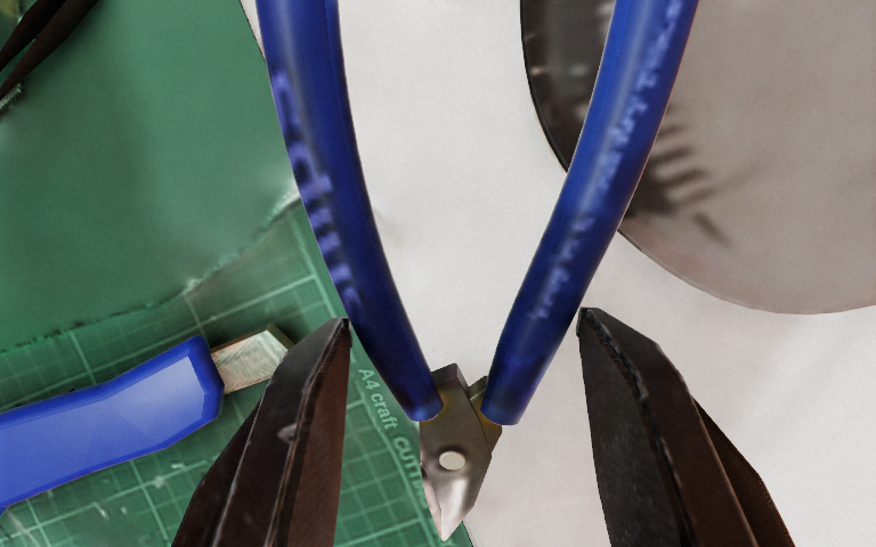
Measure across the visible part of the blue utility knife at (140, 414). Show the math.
True span ≈ 3.2 cm
Opposite edges: (123, 372), (156, 451)
Span in pixels = √((156 - 123)² + (451 - 372)²) = 86 px
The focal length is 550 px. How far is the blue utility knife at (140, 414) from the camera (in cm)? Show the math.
Distance = focal length × true span / span in pixels = 550 × 3.2 / 86 = 20.5 cm
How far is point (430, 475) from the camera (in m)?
0.124
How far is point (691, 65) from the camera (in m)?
0.139
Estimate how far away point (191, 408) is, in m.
0.197
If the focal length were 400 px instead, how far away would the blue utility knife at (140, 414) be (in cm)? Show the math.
Distance = focal length × true span / span in pixels = 400 × 3.2 / 86 = 14.9 cm
